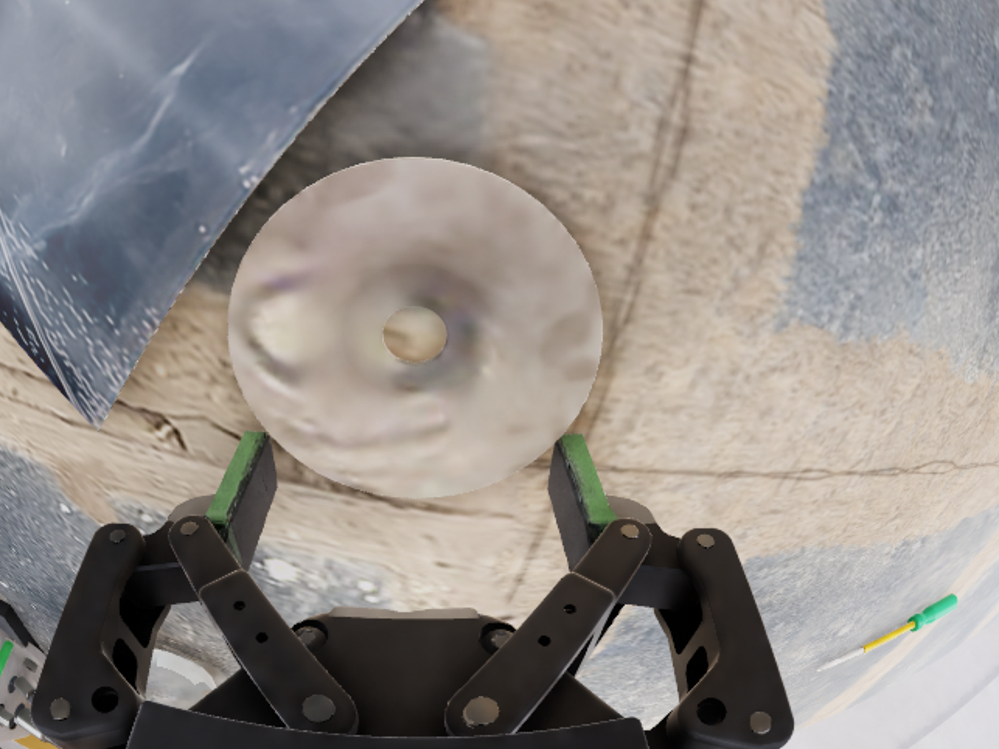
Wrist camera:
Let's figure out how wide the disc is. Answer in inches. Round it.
4
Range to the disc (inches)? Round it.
6
